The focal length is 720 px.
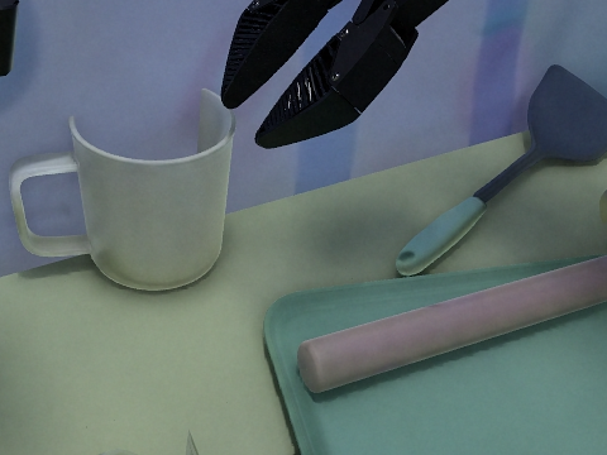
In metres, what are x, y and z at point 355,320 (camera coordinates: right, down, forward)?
(0.034, 0.060, 0.464)

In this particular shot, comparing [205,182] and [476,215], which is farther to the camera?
[476,215]

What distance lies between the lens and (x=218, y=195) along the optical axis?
0.445 m

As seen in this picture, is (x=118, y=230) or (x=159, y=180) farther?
(x=118, y=230)

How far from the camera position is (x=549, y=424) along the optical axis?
418 millimetres

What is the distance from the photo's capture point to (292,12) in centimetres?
39.5

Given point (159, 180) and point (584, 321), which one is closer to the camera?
point (159, 180)

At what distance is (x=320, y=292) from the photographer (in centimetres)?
46.8

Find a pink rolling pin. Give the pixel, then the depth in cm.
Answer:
(419,339), 42.2 cm

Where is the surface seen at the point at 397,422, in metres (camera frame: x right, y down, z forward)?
(0.053, 0.111, 0.406)

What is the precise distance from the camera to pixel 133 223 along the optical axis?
425 mm

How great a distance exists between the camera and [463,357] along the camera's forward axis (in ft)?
1.479

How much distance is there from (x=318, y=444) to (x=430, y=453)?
0.062 m

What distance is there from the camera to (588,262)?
493 millimetres

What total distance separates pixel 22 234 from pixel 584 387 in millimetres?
357

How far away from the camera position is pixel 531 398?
0.431m

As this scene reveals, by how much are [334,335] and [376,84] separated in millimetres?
145

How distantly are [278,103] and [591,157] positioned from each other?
0.391 m

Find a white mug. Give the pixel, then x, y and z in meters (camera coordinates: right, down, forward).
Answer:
(181, 200), at (-0.071, -0.016, 0.421)
